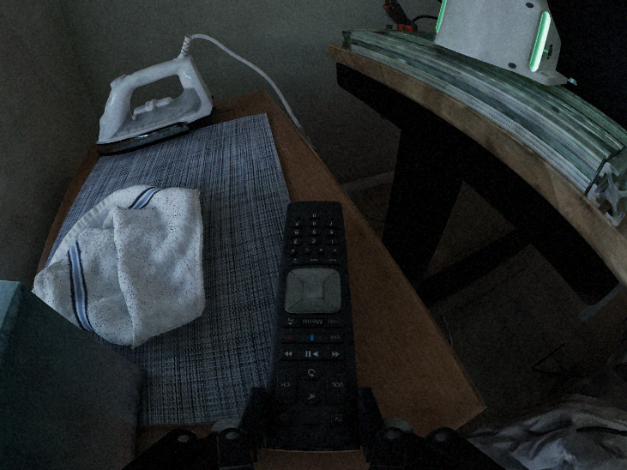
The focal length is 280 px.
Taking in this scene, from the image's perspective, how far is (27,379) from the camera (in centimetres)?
6.9

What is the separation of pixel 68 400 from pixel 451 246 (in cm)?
115.2

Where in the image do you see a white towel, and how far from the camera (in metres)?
(127, 248), 0.215 metres

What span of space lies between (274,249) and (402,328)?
0.13 meters

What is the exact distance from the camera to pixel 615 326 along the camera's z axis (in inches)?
26.49

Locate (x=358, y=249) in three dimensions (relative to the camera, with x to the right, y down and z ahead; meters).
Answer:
(0.040, 0.013, 0.253)

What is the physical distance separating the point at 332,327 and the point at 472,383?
12.2 cm

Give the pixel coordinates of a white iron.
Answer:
(114,120)

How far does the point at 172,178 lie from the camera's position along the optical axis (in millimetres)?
343

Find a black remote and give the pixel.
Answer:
(318, 378)

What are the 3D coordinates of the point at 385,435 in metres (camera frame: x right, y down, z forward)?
(0.028, 0.077, 0.087)

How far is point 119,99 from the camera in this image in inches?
14.23

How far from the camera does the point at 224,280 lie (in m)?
0.23

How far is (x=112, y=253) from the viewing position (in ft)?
0.73

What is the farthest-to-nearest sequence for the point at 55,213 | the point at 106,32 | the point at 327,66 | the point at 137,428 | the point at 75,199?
the point at 327,66
the point at 106,32
the point at 55,213
the point at 75,199
the point at 137,428

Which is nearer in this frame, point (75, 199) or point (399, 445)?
point (399, 445)

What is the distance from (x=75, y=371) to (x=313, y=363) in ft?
0.45

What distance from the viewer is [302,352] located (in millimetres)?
142

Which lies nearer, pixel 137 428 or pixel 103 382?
pixel 103 382

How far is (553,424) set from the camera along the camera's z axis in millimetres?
199
